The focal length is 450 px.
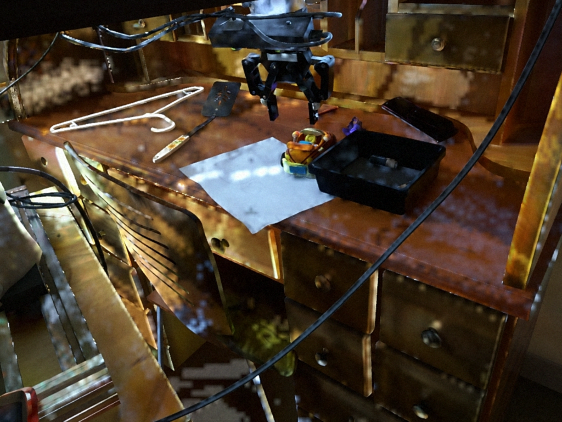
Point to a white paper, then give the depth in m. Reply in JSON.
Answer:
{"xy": [265, 189], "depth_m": 0.775}

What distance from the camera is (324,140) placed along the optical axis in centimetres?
80.4

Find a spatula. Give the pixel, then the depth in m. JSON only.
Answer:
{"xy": [213, 107], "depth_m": 1.112}

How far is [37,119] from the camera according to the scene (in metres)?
1.186

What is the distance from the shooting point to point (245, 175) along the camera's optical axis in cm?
82.6

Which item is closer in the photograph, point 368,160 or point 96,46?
point 96,46

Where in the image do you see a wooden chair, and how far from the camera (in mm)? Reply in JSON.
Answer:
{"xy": [158, 243], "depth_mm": 825}

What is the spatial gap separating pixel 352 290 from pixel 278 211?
0.407 m

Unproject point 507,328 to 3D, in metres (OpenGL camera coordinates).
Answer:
(0.290, -0.150, -0.581)

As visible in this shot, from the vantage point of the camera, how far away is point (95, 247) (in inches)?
50.82

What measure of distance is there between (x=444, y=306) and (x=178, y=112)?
0.814 meters

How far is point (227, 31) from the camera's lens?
1.883 feet

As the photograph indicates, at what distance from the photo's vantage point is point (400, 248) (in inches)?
24.36

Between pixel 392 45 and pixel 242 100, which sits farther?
pixel 242 100

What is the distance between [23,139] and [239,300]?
73.4 centimetres

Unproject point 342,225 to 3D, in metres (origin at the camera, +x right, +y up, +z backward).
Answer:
(0.091, -0.022, -0.674)

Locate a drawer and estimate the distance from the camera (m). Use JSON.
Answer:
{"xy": [465, 44], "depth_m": 0.738}

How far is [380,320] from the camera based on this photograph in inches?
28.40

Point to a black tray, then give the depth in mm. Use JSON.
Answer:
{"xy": [363, 184], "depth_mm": 677}

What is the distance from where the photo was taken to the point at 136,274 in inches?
47.50

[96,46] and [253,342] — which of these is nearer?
[96,46]

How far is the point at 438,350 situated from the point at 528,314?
161 mm
